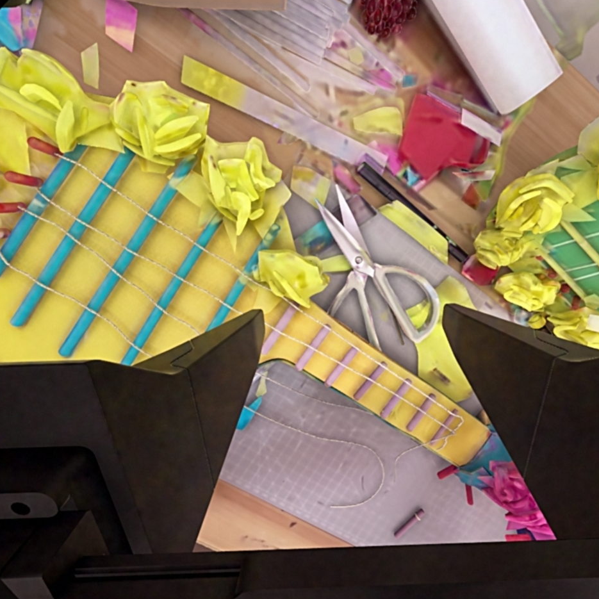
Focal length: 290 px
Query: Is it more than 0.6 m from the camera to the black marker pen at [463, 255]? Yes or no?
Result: No.
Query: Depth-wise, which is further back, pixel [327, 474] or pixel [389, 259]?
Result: Pixel [327, 474].
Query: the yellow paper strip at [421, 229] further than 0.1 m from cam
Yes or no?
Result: Yes.
